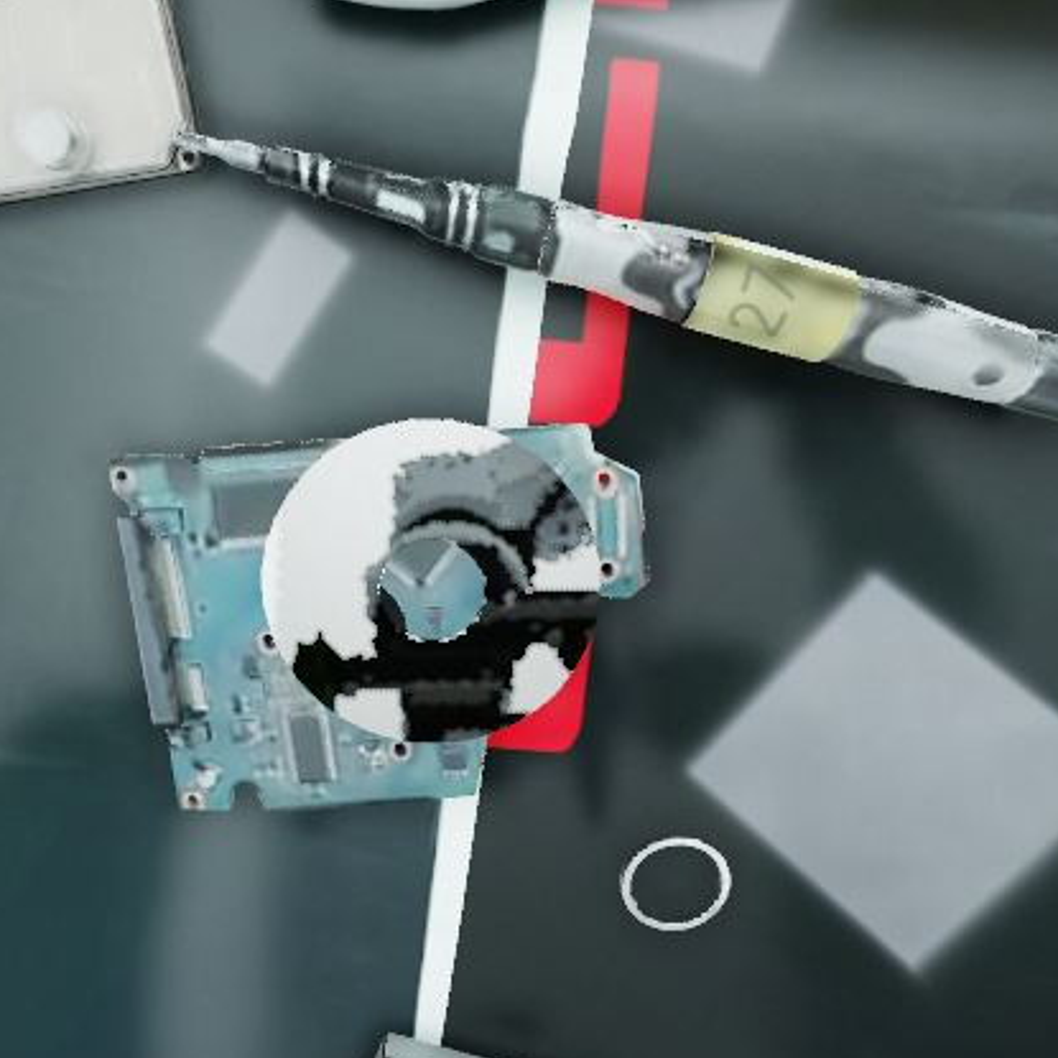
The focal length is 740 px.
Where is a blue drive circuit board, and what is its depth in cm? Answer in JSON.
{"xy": [207, 676], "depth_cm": 14.7}
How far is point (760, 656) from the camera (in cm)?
15.0
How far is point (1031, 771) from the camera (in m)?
0.158
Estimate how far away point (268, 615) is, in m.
0.143
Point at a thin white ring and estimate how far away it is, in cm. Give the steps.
Location: (715, 903)
Edge pixels: (620, 880), (728, 880)
Apparent size = 728 − 620 = 108 px
Real size ≈ 2.4 cm
Depth = focal length × real size ÷ apparent size = 740 × 2.4 ÷ 108 = 16.4 cm
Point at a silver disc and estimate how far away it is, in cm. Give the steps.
Location: (363, 483)
Edge pixels: (313, 463), (547, 698)
Apparent size = √((547 − 313)² + (698 − 463)²) = 332 px
Real size ≈ 6.4 cm
Depth = focal length × real size ÷ apparent size = 740 × 6.4 ÷ 332 = 14.3 cm
